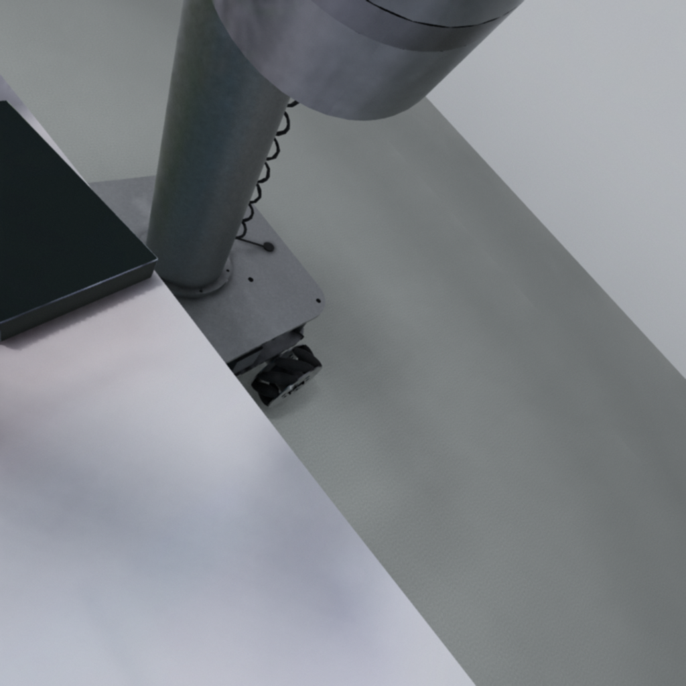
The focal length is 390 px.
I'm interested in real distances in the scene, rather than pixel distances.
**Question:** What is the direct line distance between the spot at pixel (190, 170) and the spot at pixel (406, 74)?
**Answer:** roughly 60.8 centimetres

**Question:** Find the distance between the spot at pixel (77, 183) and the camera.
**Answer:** roughly 26.9 centimetres

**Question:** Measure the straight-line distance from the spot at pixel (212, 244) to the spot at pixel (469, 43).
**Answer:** roughly 71.4 centimetres

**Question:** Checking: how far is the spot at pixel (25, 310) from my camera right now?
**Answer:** roughly 21.4 centimetres

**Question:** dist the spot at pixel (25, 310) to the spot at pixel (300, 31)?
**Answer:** roughly 22.5 centimetres

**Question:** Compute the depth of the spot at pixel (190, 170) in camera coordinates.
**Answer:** roughly 59.1 centimetres

